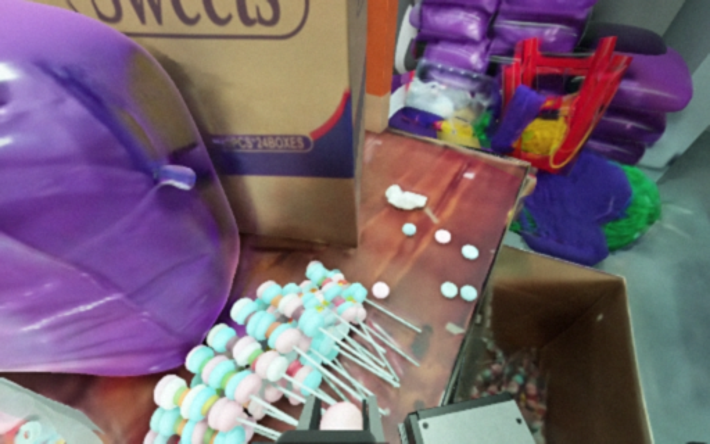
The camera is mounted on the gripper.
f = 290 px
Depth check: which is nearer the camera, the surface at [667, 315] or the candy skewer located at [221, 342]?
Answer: the candy skewer located at [221, 342]
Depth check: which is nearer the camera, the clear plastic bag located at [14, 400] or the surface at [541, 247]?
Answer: the clear plastic bag located at [14, 400]
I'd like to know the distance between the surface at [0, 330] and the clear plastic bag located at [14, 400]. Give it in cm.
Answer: 11.1 cm
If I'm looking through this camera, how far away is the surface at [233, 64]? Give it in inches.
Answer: 12.0 in
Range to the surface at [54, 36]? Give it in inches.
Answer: 7.3 in
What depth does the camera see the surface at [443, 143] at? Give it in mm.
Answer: 721 mm
